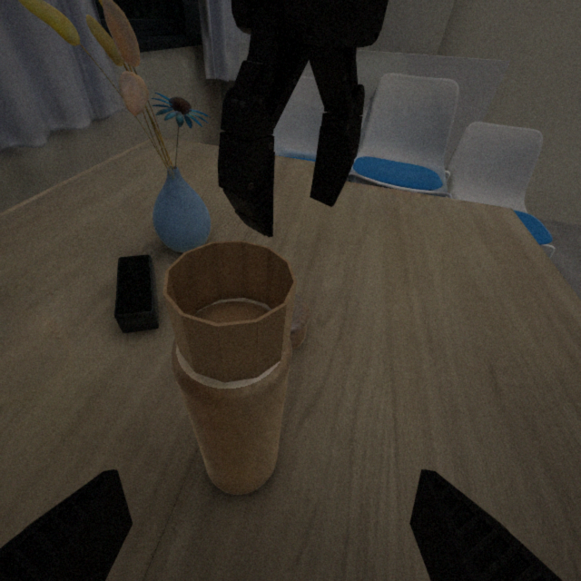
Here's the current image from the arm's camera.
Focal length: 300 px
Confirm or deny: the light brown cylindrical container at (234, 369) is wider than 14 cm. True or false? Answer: False
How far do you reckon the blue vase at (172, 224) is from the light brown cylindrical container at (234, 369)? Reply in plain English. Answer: Straight-line distance, the blue vase at (172, 224) to the light brown cylindrical container at (234, 369): 35.2 cm.
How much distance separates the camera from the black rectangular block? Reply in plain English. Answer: In this image, the depth of the black rectangular block is roughly 36.3 cm.
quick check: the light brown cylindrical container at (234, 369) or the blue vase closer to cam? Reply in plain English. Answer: In this photo, of the light brown cylindrical container at (234, 369) and the blue vase, the one closer to the camera is the light brown cylindrical container.
